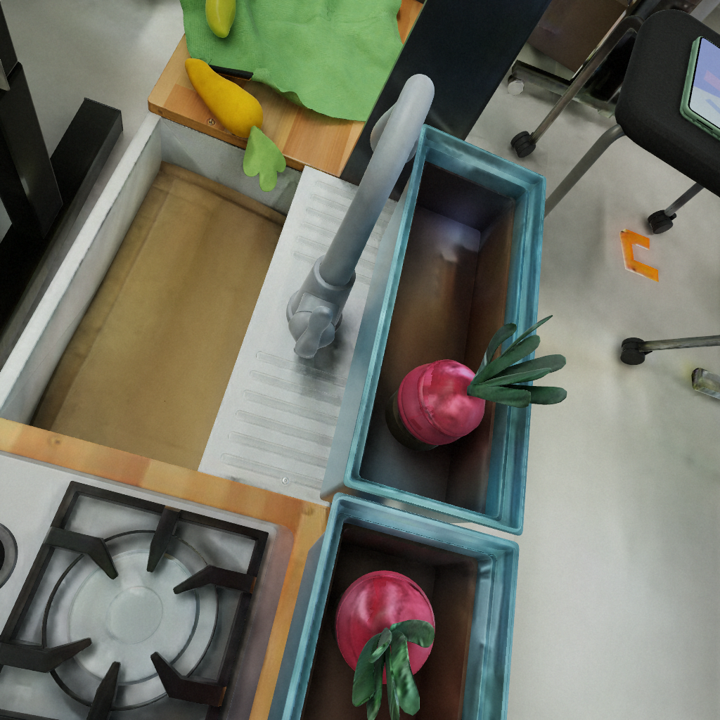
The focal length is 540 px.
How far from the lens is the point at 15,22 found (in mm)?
1197

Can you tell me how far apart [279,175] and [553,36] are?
1.616 metres

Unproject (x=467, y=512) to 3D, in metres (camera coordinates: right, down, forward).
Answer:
(0.058, 0.082, 0.290)

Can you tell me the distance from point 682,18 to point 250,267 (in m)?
1.148

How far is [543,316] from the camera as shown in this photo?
1.349 metres

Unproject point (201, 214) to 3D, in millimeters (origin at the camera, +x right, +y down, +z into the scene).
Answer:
(-173, -158, 587)

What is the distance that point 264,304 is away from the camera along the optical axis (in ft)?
1.557

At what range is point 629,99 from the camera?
982 millimetres

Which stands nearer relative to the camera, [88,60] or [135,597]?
[135,597]

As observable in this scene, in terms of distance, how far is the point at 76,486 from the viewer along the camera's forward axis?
35.3 centimetres

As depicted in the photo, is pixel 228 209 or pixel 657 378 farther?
pixel 657 378

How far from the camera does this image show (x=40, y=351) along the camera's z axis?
429mm

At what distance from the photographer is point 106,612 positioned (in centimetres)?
33.5

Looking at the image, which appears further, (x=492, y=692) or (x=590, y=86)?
(x=590, y=86)

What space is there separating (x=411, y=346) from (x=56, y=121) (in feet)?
3.697

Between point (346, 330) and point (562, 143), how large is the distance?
145.9 cm

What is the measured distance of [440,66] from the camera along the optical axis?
0.427 metres
